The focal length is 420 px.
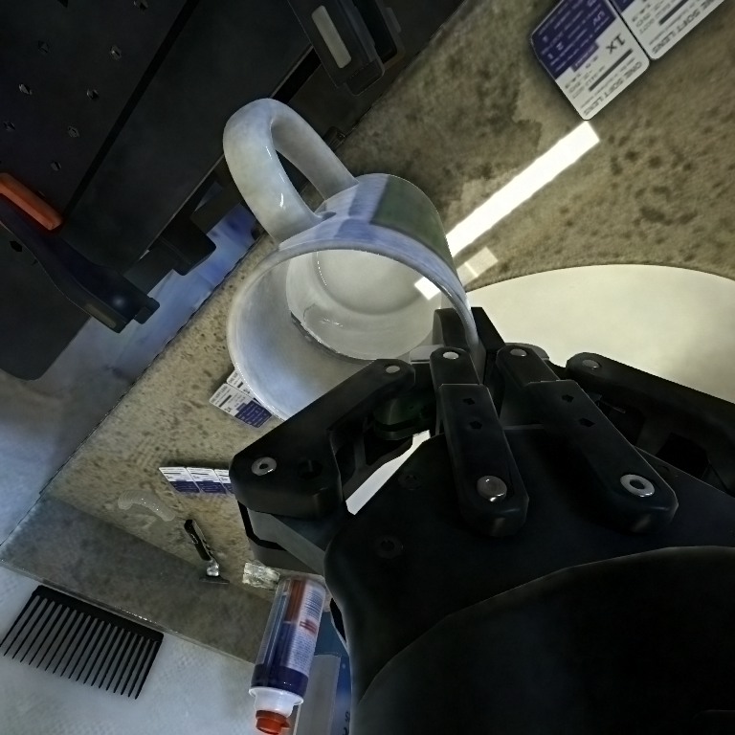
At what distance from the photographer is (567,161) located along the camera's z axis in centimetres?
21.0

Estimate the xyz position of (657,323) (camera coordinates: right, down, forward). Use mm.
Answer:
(269, -40, 394)

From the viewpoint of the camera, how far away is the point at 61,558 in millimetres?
476

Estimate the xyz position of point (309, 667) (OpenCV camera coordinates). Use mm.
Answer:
(-68, 352, 498)

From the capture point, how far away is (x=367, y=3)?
0.688ft

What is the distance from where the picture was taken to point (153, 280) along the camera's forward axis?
0.983 ft

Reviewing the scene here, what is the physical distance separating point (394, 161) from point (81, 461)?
43.5 cm

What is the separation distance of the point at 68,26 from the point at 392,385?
0.230m

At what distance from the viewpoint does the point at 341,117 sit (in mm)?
937

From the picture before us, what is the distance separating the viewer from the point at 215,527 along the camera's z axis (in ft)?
1.633

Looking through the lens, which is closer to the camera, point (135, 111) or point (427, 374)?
point (427, 374)

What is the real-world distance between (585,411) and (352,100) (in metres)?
1.011

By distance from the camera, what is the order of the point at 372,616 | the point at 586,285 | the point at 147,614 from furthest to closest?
the point at 147,614, the point at 586,285, the point at 372,616

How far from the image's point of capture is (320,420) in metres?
0.100

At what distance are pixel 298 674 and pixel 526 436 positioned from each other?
51.6 centimetres

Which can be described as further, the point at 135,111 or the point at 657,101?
the point at 135,111

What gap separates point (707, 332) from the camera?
0.371 meters

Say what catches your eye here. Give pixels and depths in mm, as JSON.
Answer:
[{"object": "translucent curved strip", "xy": [160, 507], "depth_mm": 472}, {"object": "black comb", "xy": [145, 633], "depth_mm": 505}, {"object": "black razor", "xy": [214, 577], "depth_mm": 548}, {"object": "purple white packet strip", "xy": [190, 484], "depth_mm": 430}, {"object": "mug", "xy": [355, 315], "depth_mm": 198}]
